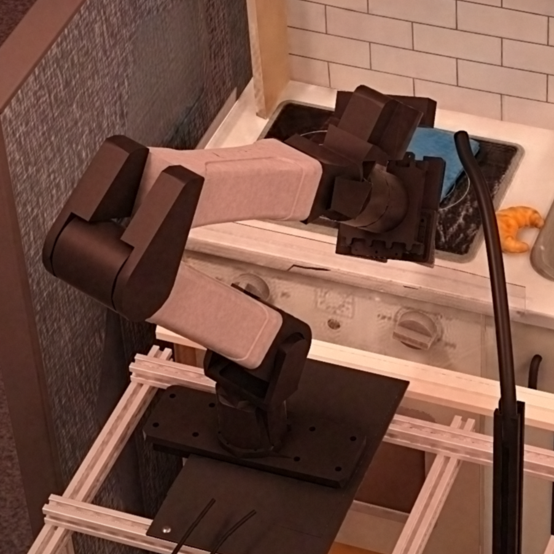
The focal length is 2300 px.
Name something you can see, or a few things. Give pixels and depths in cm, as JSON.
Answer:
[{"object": "oven knob", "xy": [420, 327], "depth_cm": 230.9}, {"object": "croissant", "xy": [507, 223], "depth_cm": 231.0}]

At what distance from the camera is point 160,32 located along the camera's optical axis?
8.170 feet

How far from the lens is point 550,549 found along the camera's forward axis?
203.9cm

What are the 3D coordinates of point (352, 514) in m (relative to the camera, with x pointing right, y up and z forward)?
(0.084, -0.265, 2.557)

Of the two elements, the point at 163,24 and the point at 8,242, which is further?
the point at 163,24

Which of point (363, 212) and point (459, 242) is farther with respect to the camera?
point (459, 242)

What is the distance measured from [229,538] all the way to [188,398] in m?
0.168

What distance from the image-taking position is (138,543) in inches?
81.22

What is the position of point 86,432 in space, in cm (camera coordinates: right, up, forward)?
(-21.0, -17.1, 252.6)

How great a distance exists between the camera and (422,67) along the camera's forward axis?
2.461m

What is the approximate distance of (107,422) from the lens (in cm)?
218.7

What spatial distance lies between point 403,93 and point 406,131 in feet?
1.501

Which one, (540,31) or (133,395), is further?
(540,31)

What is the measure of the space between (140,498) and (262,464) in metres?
0.673

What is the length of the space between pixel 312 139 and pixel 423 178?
0.340 m

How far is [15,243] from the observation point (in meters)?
2.243

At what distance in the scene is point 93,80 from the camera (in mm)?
2345

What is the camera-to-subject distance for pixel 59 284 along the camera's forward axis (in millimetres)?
2373
